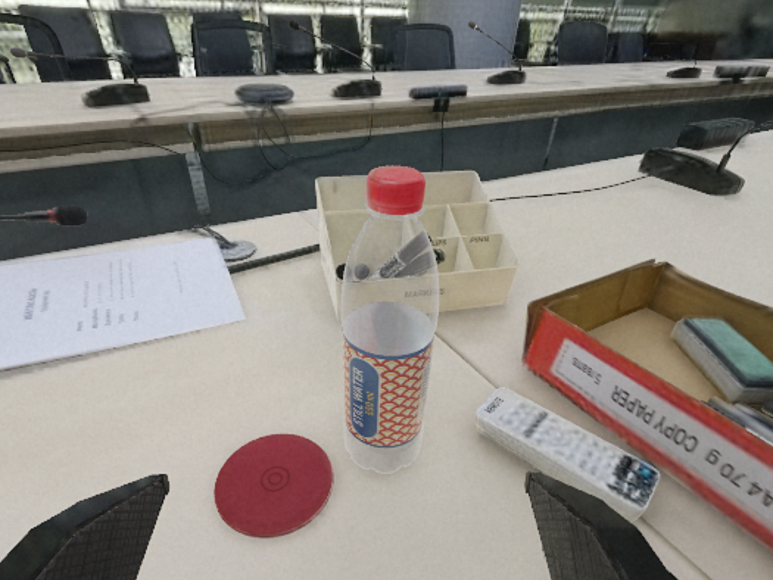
farther item, the white paper sheet at (x=193, y=287) vs the white remote control at (x=557, y=437) = the white paper sheet
object width the red round coaster at (x=301, y=480) = 3.5 inches
which nearer the green whiteboard eraser at (x=733, y=361) vs the red round coaster at (x=301, y=480) = the red round coaster
the clear water bottle at (x=376, y=411) depth (from camera) = 11.8 inches
